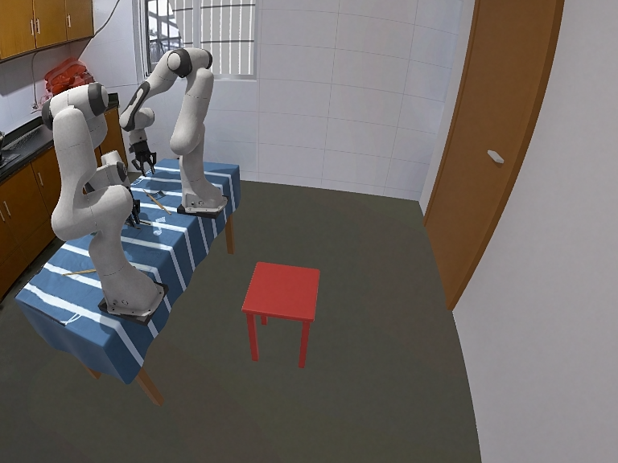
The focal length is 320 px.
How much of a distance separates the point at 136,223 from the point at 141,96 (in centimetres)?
56.1

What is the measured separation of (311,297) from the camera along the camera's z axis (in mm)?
1324

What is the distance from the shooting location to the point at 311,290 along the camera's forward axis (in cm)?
135.4

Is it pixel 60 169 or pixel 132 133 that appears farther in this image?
pixel 132 133

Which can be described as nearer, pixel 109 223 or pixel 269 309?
pixel 109 223

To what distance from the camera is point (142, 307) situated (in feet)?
2.90

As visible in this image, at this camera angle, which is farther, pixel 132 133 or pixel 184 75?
pixel 132 133

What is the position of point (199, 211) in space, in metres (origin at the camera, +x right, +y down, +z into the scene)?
(-0.493, -0.093, 1.371)

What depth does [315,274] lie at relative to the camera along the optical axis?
4.708 ft

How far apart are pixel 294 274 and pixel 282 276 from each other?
0.176ft

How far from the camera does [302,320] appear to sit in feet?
4.07

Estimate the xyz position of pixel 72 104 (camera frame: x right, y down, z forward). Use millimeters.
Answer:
(-657, -352, 656)

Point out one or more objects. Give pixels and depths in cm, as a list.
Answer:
- stool (293, 289): 135.0 cm

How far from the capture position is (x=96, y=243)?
783 mm

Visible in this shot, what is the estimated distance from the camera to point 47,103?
0.63 metres

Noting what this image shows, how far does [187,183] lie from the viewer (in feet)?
4.35

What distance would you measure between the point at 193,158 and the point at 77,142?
660 mm

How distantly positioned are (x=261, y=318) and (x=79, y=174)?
48.80 inches
